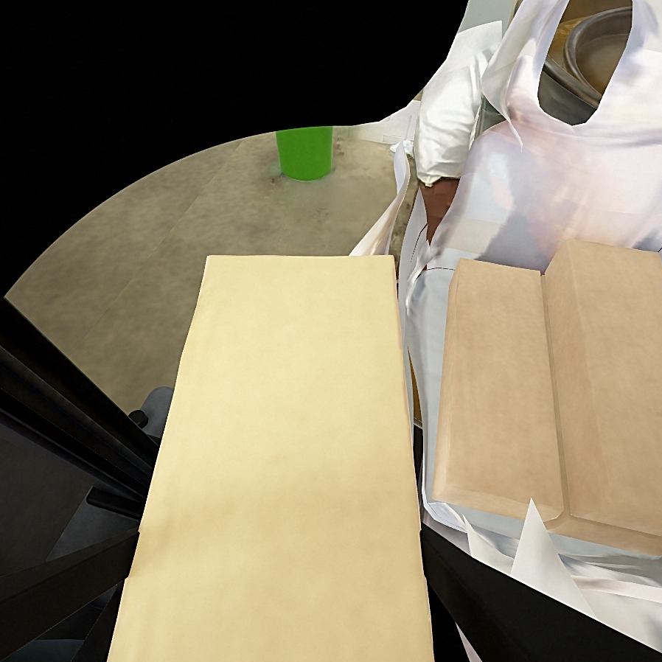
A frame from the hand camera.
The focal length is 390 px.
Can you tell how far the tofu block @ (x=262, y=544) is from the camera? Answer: Approx. 4.0 inches
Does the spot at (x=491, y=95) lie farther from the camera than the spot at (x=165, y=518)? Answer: Yes
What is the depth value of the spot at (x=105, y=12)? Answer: Approx. 0.7 inches
